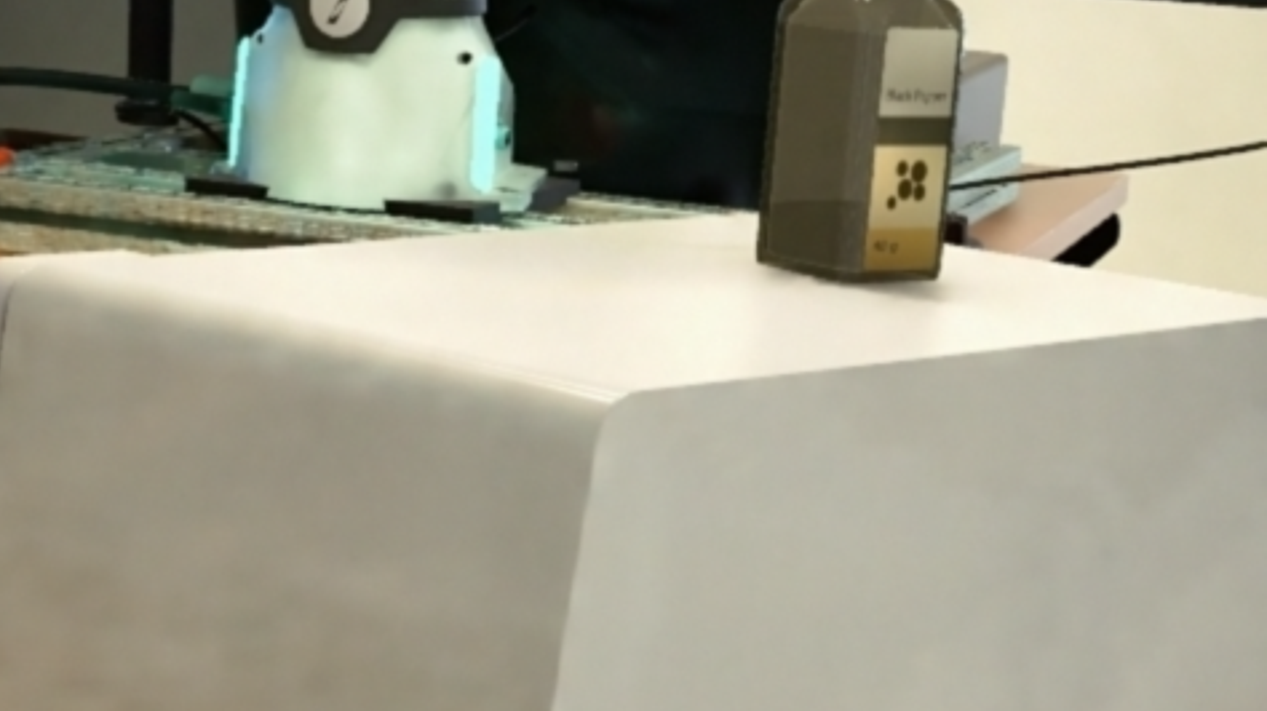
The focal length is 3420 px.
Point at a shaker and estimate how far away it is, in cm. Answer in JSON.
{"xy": [872, 54], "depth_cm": 98.9}
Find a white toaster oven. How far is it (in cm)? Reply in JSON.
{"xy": [771, 690], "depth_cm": 85.4}
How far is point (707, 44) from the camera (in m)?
2.02
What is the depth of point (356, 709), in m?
0.83
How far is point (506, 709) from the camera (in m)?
0.80
